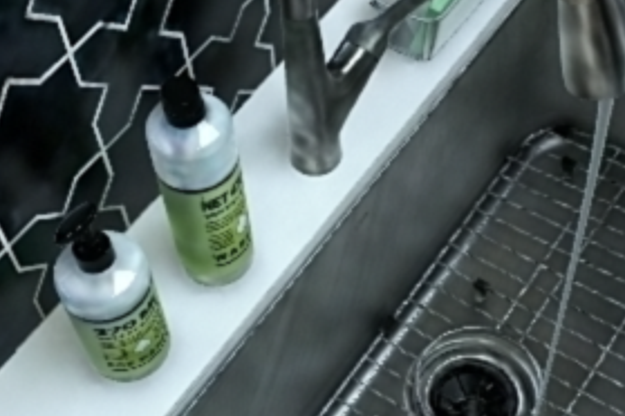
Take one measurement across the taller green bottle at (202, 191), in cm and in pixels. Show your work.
Actual size ≈ 6.0 cm
Endpoints: (163, 201), (243, 181)
Size in pixels = √((243 - 163)² + (201 - 181)²) = 82 px
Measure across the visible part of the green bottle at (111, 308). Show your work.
Actual size ≈ 6.5 cm
Endpoints: (72, 322), (158, 293)
Size in pixels = √((158 - 72)² + (322 - 293)²) = 91 px
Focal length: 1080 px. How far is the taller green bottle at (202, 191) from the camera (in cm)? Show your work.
Depth = focal length · actual size / size in pixels = 1080 · 6.0 / 82 = 79.0 cm
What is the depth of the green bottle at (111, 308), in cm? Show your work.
Depth = focal length · actual size / size in pixels = 1080 · 6.5 / 91 = 77.1 cm
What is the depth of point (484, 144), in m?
1.145
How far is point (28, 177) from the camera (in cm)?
76.6
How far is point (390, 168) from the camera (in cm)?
96.4
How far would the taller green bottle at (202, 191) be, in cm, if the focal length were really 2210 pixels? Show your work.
Depth = focal length · actual size / size in pixels = 2210 · 6.0 / 82 = 161.7 cm
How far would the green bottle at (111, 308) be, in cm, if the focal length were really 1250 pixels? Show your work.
Depth = focal length · actual size / size in pixels = 1250 · 6.5 / 91 = 89.3 cm
